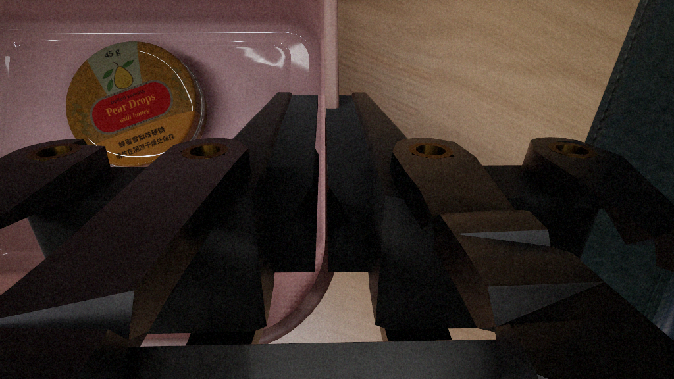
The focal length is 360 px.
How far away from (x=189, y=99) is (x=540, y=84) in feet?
0.695

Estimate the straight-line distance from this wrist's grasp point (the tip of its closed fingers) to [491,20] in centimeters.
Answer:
18.4

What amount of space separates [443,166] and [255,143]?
0.035 meters

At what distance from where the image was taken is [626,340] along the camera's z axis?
0.069ft

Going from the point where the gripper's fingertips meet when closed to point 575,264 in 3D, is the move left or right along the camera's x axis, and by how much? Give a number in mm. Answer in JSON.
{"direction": "right", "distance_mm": 23}

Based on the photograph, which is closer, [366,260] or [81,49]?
[366,260]

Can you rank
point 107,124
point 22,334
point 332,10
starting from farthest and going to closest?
1. point 107,124
2. point 332,10
3. point 22,334

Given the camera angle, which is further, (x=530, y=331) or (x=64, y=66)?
(x=64, y=66)

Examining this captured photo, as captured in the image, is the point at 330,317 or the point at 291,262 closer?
the point at 291,262

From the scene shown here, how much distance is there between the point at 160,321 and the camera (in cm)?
5.5

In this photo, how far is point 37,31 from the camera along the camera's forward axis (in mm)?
217

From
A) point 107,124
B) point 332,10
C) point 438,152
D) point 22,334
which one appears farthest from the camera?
point 107,124

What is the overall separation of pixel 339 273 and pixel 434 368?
192 millimetres

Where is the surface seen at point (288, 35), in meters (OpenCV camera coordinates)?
(-0.030, -0.095, 0.222)

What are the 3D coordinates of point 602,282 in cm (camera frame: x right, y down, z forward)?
(1.9, 0.7, 2.6)

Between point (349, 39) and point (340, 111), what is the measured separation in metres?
0.156

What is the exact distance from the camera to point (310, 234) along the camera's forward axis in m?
0.071

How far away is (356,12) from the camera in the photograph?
0.228 meters

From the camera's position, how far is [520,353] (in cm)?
2.1

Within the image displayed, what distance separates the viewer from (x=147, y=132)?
19.1 cm

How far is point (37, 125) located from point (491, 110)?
0.275m

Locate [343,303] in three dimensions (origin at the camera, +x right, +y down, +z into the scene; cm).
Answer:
(0.4, 6.7, 21.2)

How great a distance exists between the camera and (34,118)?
0.214 metres

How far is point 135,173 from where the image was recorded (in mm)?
53

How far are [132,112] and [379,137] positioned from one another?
0.173 meters

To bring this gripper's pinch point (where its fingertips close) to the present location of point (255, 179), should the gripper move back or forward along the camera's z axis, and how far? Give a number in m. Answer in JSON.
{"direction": "back", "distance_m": 0.058}

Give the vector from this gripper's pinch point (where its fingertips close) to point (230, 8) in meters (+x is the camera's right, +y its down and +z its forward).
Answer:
(-0.056, -0.085, 0.095)
